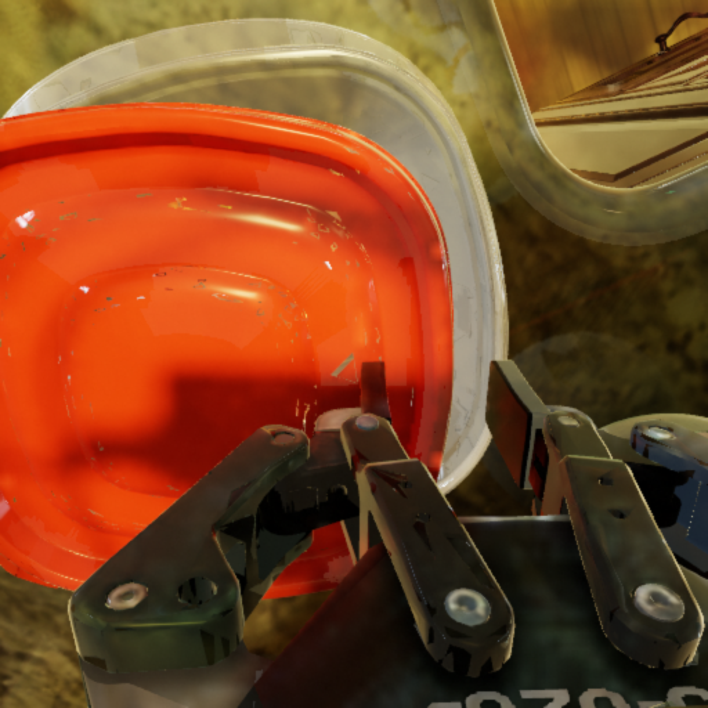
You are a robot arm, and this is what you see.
- How far would I have to move to get from pixel (x=473, y=705) to pixel (x=71, y=38) in a straight line?
A) 26 centimetres
B) 12 centimetres
C) 18 centimetres
D) 9 centimetres
- A
- Checking: how far is pixel (x=544, y=382) from my camera right now?
A) 27 centimetres
B) 13 centimetres
C) 19 centimetres
D) 9 centimetres
- A
- Depth estimate for pixel (x=473, y=705), please.
A) 24 centimetres
B) 10 centimetres
C) 6 centimetres
D) 16 centimetres
- C
- Pixel (x=654, y=494) and pixel (x=463, y=103): which one is nearer to the camera?
A) pixel (x=654, y=494)
B) pixel (x=463, y=103)
- A
- What's the distance from my viewpoint to pixel (x=362, y=599)?
A) 13 centimetres
B) 31 centimetres
C) 20 centimetres
D) 8 centimetres
- D
- Work out which of pixel (x=71, y=38) and pixel (x=228, y=693) is closer to the camera.
A) pixel (x=228, y=693)
B) pixel (x=71, y=38)
- A
